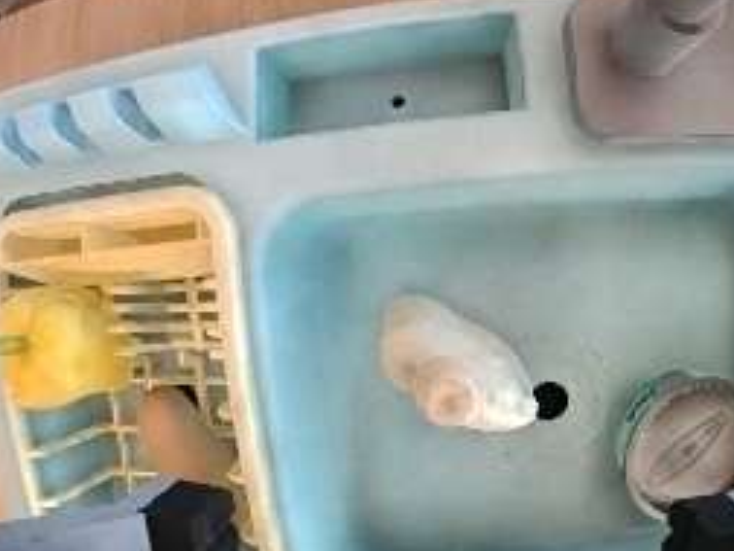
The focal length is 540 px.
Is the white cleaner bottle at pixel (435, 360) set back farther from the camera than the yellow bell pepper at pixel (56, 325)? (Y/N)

N.

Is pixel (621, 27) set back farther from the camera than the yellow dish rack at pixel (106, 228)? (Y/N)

N.

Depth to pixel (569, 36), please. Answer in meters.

0.151 m.

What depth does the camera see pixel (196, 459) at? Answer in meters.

0.215 m.

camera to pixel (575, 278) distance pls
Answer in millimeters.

217 mm.

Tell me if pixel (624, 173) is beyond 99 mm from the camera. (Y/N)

Y.

